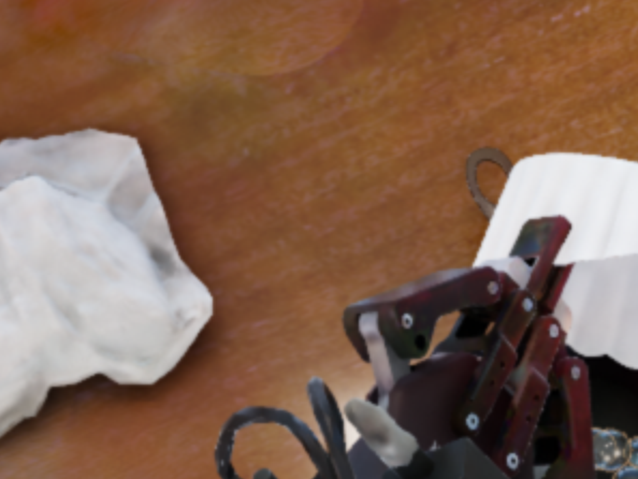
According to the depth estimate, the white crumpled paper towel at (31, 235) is 5.2 ft from the camera.
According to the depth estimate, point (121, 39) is 5.5 ft from the camera.
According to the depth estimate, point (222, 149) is 5.4 ft from the camera.
